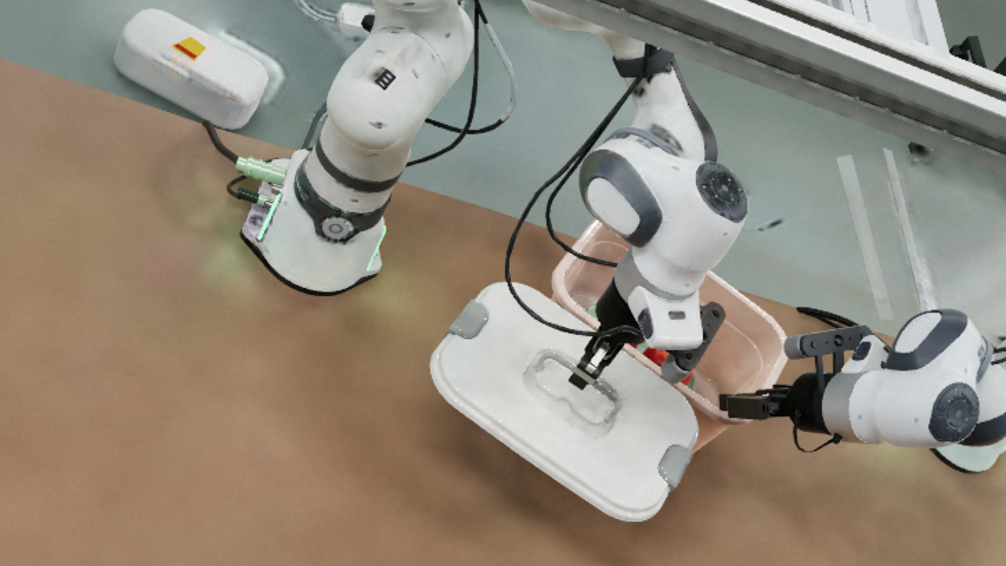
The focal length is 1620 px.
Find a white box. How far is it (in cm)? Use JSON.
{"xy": [202, 69], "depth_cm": 317.2}
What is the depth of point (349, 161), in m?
1.947
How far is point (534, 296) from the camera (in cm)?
203.5
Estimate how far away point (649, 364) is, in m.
2.103
